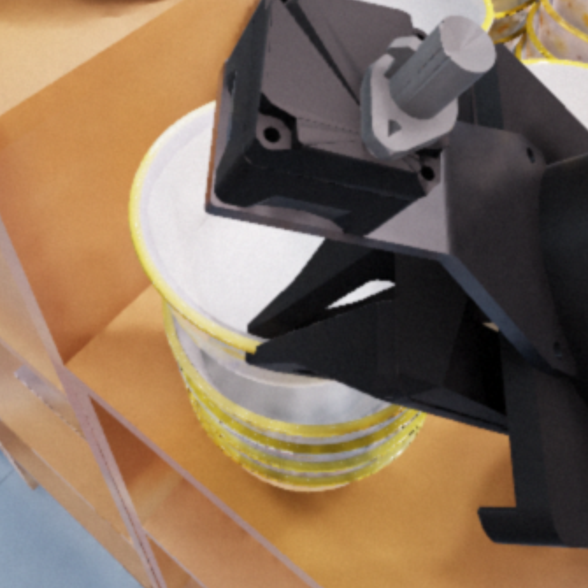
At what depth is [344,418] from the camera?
30.0 centimetres

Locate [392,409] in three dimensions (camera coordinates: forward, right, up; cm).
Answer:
(26.2, 3.5, -4.0)

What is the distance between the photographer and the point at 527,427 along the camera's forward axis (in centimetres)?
12.5

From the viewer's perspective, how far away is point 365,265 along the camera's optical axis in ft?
0.540

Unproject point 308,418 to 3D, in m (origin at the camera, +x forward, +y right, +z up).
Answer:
(0.306, 0.006, -0.051)

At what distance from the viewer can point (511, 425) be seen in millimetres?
127

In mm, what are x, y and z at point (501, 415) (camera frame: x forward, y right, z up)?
(159, 45, -25)

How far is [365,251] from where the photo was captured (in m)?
0.159

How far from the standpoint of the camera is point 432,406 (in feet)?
0.496

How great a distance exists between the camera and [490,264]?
11.5 cm

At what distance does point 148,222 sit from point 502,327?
0.491ft

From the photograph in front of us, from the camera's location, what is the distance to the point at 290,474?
315 millimetres

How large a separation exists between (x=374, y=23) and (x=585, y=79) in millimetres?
306

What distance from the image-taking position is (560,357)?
0.129m
